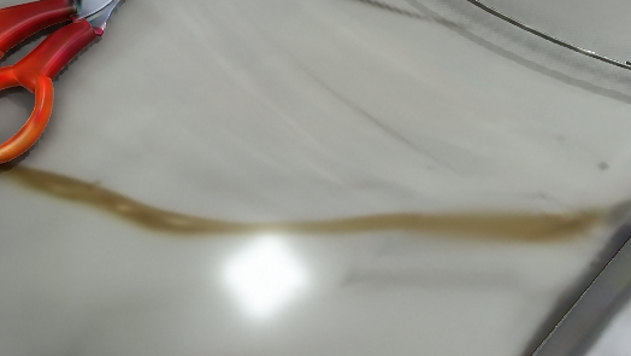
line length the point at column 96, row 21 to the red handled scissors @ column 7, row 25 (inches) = 1.2
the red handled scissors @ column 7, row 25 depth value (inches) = 9.7
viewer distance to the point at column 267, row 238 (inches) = 8.8
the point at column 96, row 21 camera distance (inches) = 9.9
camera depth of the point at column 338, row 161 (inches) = 9.2
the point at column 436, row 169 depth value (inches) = 9.1
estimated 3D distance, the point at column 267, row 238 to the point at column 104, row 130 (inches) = 2.7
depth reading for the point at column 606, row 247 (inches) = 8.6
